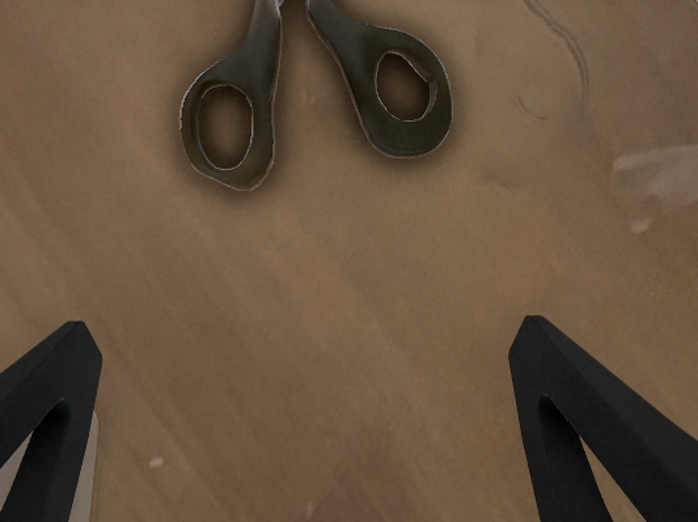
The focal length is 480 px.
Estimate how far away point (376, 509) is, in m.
0.160
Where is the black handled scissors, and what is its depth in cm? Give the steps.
Pixel: (333, 29)
Edge pixels: (347, 86), (428, 46)
Size in the image = √((428 - 347)² + (86 - 46)²) = 90 px
Real size ≈ 2.9 cm
Distance from the camera = focal length · real size / size in the image = 480 · 2.9 / 90 = 15.5 cm
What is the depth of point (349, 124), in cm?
16.4
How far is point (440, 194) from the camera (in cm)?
16.2
